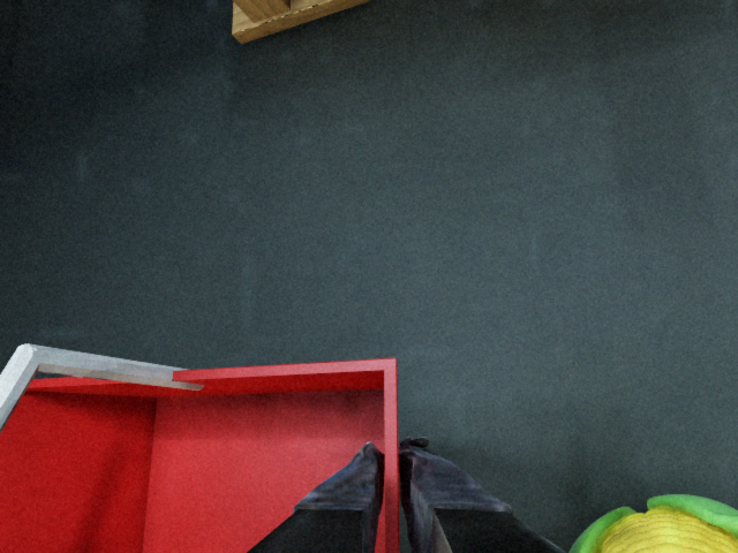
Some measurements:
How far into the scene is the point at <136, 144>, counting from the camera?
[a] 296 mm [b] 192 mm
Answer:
[a] 296 mm
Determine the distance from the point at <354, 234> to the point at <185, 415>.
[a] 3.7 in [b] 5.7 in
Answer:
[a] 3.7 in
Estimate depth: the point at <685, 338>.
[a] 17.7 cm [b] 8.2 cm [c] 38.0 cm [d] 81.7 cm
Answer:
[a] 17.7 cm
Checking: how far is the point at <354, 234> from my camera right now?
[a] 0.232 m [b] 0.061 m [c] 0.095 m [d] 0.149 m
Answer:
[a] 0.232 m
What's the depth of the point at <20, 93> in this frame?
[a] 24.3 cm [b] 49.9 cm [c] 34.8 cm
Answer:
[c] 34.8 cm
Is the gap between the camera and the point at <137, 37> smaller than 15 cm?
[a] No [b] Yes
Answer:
[a] No
